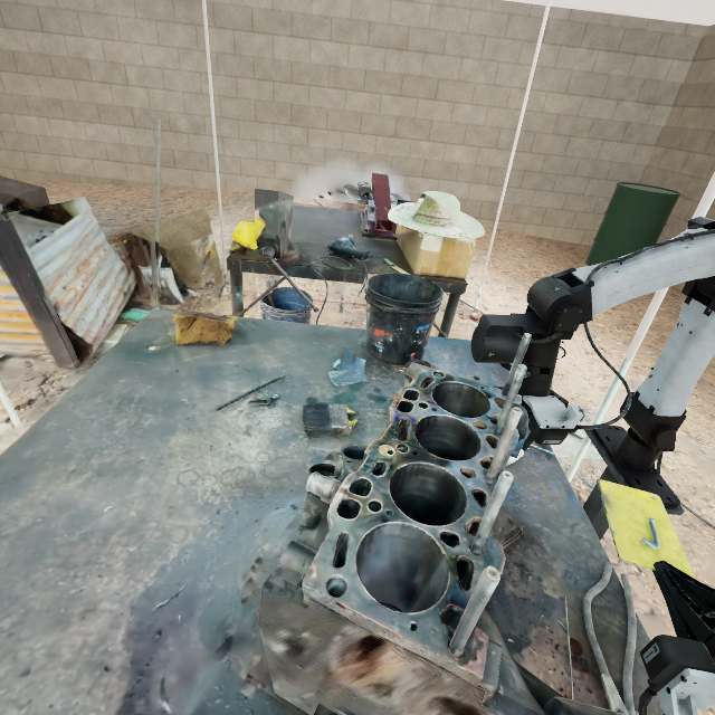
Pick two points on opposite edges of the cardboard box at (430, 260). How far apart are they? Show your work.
Actual span: about 15.1 cm
Edges: (428, 274), (436, 235)
Apparent span = sqrt((436 - 428)^2 + (274 - 235)^2) = 40 px
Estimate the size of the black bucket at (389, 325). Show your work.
Actual span: about 24.5 cm
Edges: (403, 273), (403, 366)
Apparent span = 366 - 273 = 93 px
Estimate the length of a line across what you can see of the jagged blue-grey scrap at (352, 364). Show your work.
Actual span: about 8.3 cm
Edges: (333, 368), (365, 362)
Apparent span = sqrt((365 - 333)^2 + (368 - 362)^2) = 33 px
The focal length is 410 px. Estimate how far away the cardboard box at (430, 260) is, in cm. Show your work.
Distance = focal length * actual span / apparent span = 410 * 15.1 / 40 = 154.8 cm
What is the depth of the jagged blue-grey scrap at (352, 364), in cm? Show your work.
Distance = focal length * actual span / apparent span = 410 * 8.3 / 33 = 103.1 cm
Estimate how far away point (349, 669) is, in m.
0.343
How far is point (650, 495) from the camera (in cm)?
53.6
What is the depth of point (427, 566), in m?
0.370
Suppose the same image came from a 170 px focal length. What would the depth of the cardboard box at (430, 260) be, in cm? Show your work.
Distance = focal length * actual span / apparent span = 170 * 15.1 / 40 = 64.2 cm
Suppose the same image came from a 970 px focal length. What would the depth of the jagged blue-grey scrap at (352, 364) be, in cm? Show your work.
Distance = focal length * actual span / apparent span = 970 * 8.3 / 33 = 244.0 cm
